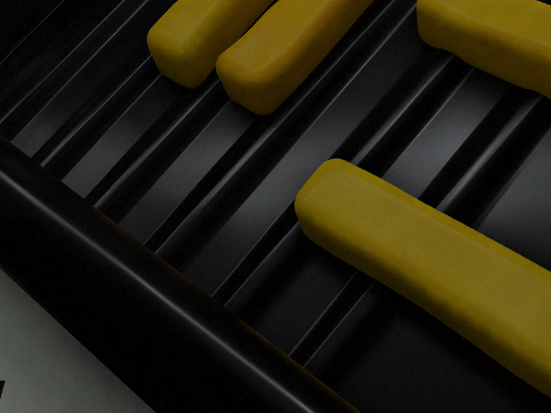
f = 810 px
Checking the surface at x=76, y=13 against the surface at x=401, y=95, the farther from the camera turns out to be the surface at x=76, y=13.
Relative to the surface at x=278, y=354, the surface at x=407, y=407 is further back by 22 mm.
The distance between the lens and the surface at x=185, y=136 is 154 mm.
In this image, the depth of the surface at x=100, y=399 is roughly 135 mm.
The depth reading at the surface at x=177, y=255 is 142 mm.
